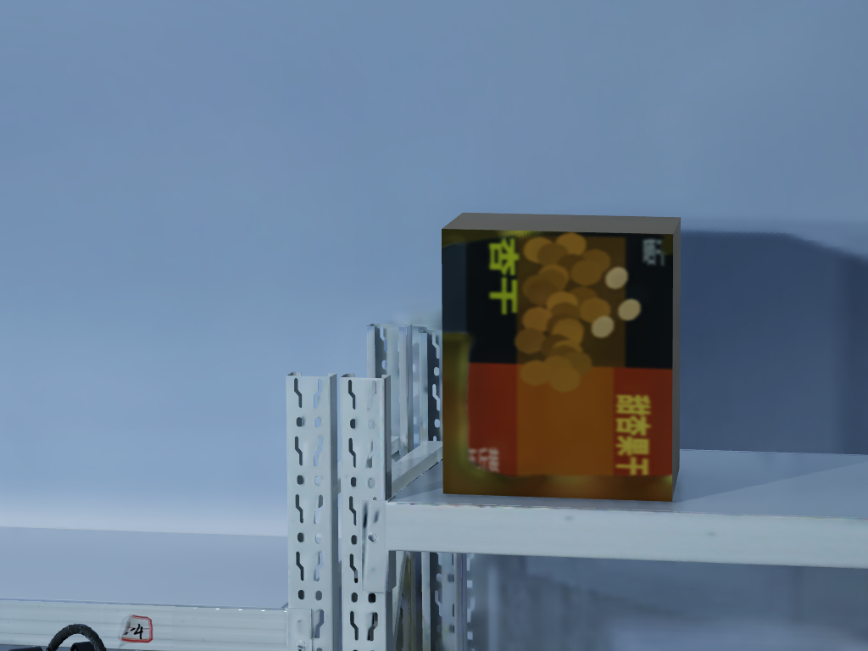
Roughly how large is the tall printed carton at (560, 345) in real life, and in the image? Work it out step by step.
Physical size ≈ 29.7 cm
Edges: (559, 497), (561, 214)
Size in pixels = √((561 − 559)² + (497 − 214)²) = 283 px
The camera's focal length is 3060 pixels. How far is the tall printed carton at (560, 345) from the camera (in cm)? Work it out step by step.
Distance from the camera = focal length × physical size ÷ size in pixels = 3060 × 29.7 ÷ 283 = 321.1 cm
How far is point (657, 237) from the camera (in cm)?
307.2
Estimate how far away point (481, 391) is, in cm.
313.1
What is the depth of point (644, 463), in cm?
310.3
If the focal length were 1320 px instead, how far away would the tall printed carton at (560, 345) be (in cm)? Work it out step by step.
Distance from the camera = focal length × physical size ÷ size in pixels = 1320 × 29.7 ÷ 283 = 138.5 cm
